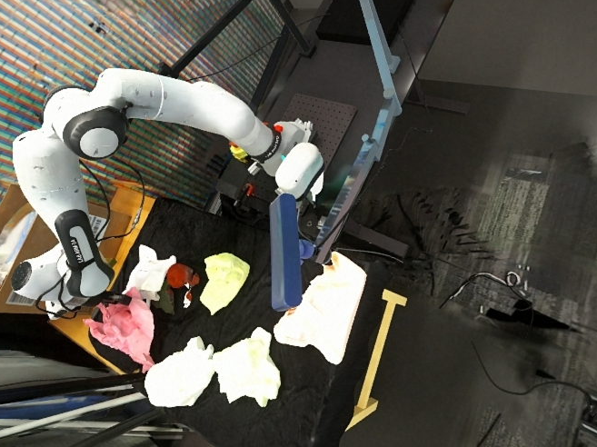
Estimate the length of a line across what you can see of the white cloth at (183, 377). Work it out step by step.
True span ≈ 16.2 cm
Opposite edges: (168, 356), (198, 397)
Span in pixels = √((198 - 168)² + (397 - 356)²) = 51 px
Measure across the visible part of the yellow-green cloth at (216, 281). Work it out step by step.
True span ≈ 18.0 cm
Opposite edges: (203, 303), (234, 256)
Span in pixels = √((234 - 203)² + (303 - 256)²) = 56 px
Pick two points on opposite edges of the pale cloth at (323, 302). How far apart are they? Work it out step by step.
True span ≈ 25.1 cm
Opposite edges: (307, 344), (342, 255)
Span in pixels = √((342 - 307)² + (344 - 255)²) = 96 px
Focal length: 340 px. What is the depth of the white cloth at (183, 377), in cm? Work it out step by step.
Distance = focal length · true span / span in pixels = 340 · 16.2 / 51 = 108.0 cm
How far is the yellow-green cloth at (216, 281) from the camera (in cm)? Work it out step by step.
Distance = focal length · true span / span in pixels = 340 · 18.0 / 56 = 109.3 cm
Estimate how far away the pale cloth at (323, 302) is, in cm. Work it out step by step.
Distance = focal length · true span / span in pixels = 340 · 25.1 / 96 = 88.9 cm
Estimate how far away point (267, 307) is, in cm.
104.1
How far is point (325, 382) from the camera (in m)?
0.901
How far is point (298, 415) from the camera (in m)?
0.898
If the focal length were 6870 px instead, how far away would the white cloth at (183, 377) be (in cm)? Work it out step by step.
Distance = focal length · true span / span in pixels = 6870 · 16.2 / 51 = 2182.2 cm
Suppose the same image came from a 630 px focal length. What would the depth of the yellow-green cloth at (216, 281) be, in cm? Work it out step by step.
Distance = focal length · true span / span in pixels = 630 · 18.0 / 56 = 202.5 cm
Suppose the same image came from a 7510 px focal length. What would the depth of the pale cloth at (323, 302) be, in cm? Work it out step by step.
Distance = focal length · true span / span in pixels = 7510 · 25.1 / 96 = 1963.6 cm
